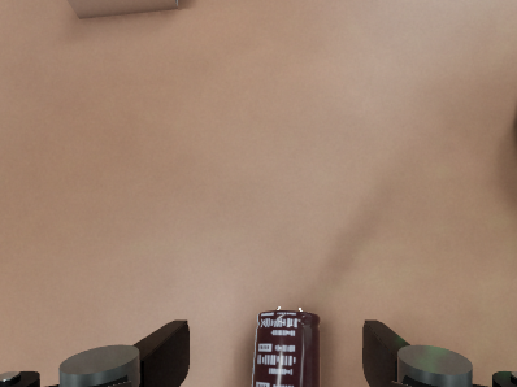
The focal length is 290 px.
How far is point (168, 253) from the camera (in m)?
0.185
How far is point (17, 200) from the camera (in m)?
0.205
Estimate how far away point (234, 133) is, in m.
0.221
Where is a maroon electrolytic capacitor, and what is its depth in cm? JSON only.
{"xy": [283, 366], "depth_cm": 12.7}
